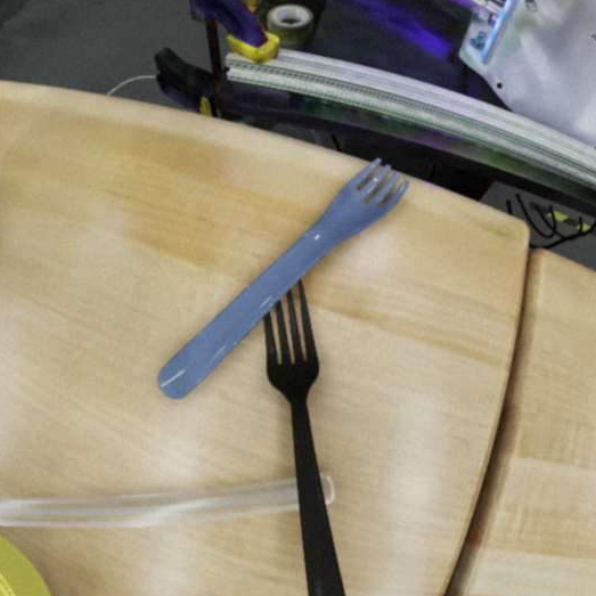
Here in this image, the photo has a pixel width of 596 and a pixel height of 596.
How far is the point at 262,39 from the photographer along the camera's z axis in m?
0.285

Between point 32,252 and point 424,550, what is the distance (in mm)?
272

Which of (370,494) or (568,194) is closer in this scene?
(370,494)

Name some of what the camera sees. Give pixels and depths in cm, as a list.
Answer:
- blue plastic utensil (173, 383): 19.6 cm
- clear plastic tube (89, 516): 17.1 cm
- black fork (319, 552): 14.4 cm

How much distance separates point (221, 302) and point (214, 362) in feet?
0.108

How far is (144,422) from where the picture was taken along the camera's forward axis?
0.195m

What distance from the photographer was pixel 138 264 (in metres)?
0.220

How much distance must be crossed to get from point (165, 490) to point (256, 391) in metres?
0.068

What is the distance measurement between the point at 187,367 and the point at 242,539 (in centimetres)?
8.8

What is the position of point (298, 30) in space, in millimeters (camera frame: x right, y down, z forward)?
(-1, -253, 347)

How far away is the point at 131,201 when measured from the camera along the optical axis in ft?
0.760

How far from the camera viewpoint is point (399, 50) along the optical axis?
0.337 m

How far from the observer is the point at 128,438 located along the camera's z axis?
0.629ft

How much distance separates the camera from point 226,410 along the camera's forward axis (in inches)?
7.82

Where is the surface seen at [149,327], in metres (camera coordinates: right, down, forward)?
(-0.076, 0.015, 0.209)

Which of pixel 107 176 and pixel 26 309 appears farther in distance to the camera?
pixel 107 176

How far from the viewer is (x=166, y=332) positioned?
0.209 m

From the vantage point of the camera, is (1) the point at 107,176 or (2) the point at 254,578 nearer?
(2) the point at 254,578
